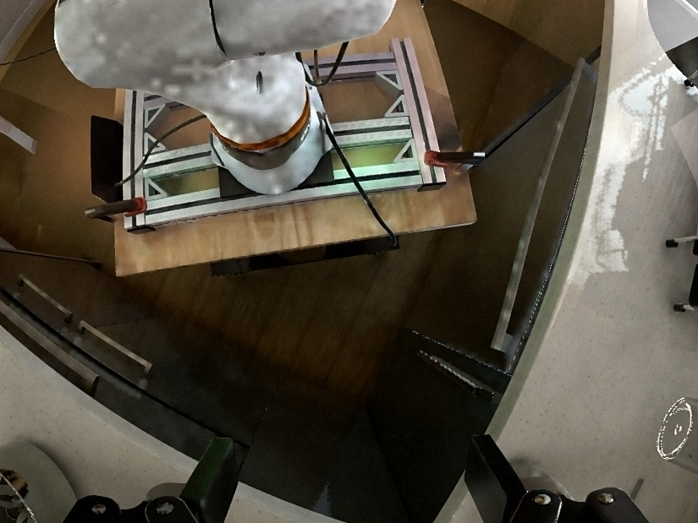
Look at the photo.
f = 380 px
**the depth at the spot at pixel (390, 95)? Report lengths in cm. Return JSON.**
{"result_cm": 60.6}

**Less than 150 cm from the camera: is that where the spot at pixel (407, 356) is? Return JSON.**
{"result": true}

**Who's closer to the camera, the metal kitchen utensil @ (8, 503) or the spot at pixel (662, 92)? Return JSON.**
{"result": "metal kitchen utensil @ (8, 503)"}

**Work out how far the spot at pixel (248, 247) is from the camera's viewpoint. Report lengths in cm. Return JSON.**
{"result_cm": 57.2}

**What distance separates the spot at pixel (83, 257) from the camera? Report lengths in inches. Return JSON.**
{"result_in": 49.4}

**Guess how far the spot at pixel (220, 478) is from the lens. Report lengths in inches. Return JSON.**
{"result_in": 4.1}

